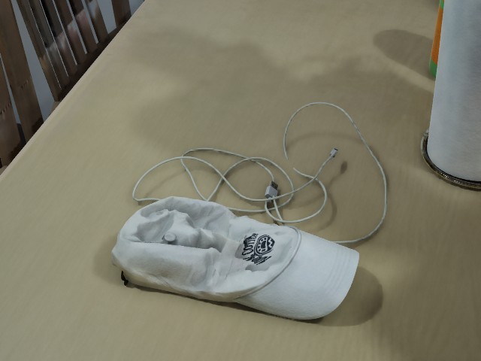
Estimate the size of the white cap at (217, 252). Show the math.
Actual size ~ 27.9 cm
Edges: (118, 233), (353, 280)
Apparent size = sqrt((353 - 118)**2 + (280 - 233)**2) = 240 px
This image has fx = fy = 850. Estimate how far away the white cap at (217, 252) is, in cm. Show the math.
Depth = focal length * actual size / apparent size = 850 * 27.9 / 240 = 98.8 cm
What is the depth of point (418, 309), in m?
0.981
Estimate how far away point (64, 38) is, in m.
1.715
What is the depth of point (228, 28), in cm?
146.1
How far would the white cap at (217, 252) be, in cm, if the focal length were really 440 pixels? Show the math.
Depth = focal length * actual size / apparent size = 440 * 27.9 / 240 = 51.1 cm
